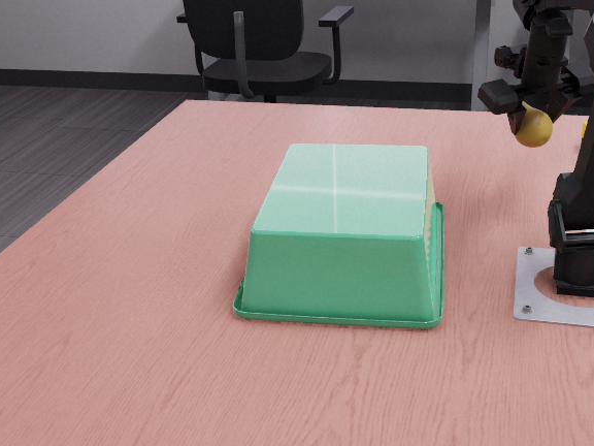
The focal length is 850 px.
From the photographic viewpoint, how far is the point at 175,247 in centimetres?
142.6

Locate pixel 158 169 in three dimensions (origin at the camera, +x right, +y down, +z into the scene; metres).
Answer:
(-0.285, -0.109, 1.748)

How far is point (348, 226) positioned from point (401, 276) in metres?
0.100

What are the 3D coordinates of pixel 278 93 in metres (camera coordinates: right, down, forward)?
(-0.069, -0.492, 3.242)

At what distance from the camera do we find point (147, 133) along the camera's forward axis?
76.95 inches

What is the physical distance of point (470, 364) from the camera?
1.096m

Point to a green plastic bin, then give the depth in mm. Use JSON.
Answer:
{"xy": [325, 250], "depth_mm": 1168}

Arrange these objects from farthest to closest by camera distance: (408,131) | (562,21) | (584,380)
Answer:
(408,131) → (562,21) → (584,380)

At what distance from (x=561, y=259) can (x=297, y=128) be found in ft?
2.789

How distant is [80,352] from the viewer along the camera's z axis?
1150 mm

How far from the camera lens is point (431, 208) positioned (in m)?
1.356

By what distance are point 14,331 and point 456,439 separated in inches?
24.92

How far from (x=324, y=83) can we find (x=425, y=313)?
230.2 centimetres

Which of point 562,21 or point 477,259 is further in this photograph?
point 477,259

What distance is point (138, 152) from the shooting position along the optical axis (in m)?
1.846

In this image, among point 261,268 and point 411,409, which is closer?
point 411,409

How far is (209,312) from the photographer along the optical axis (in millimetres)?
1234

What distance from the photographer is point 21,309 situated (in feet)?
4.133

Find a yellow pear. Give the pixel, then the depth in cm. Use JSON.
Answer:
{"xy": [536, 134], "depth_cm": 140.1}
